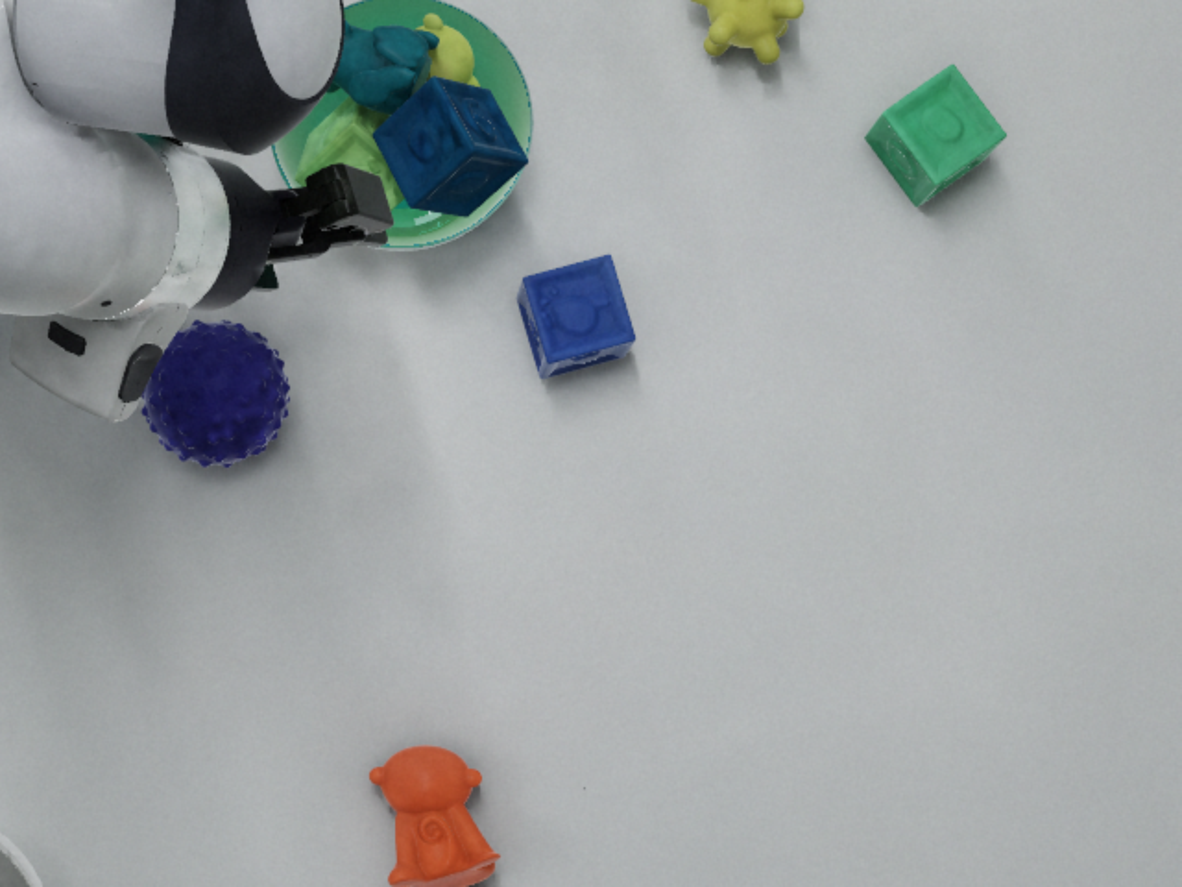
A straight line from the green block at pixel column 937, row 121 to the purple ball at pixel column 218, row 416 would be 1.5 feet long.
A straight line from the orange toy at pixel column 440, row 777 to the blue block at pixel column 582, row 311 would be 0.9 feet long.
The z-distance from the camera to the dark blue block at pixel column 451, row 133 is 4.2 feet.
